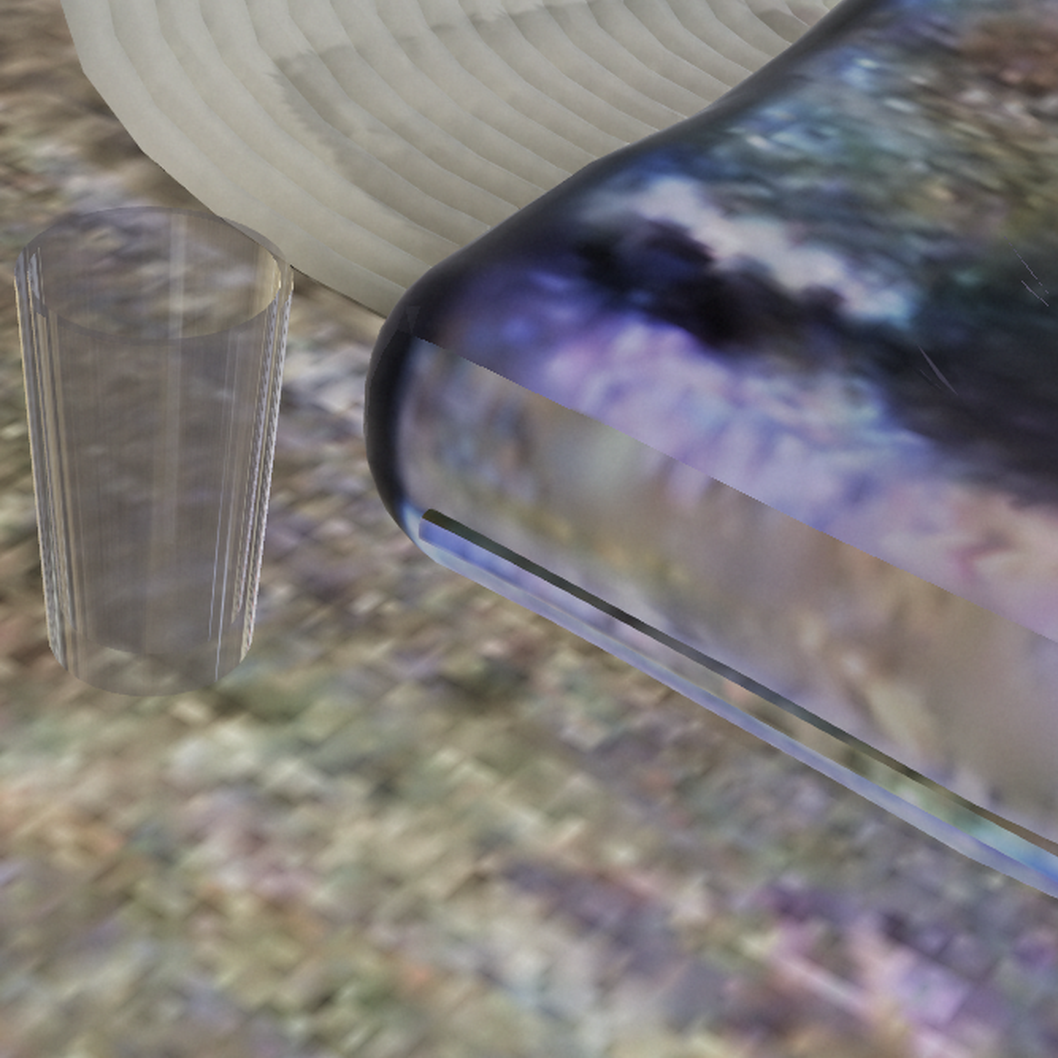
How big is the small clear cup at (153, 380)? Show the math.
Actual span ~ 6.1 cm
Endpoints: (153, 206), (153, 695)
Span in pixels = 695 - 206 = 489 px
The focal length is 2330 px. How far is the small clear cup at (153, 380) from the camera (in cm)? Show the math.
Depth = focal length * actual span / span in pixels = 2330 * 6.1 / 489 = 29.1 cm
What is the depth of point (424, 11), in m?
0.467
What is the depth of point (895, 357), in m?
0.288
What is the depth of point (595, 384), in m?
0.279
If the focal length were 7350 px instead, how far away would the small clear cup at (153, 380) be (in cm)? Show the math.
Depth = focal length * actual span / span in pixels = 7350 * 6.1 / 489 = 91.7 cm
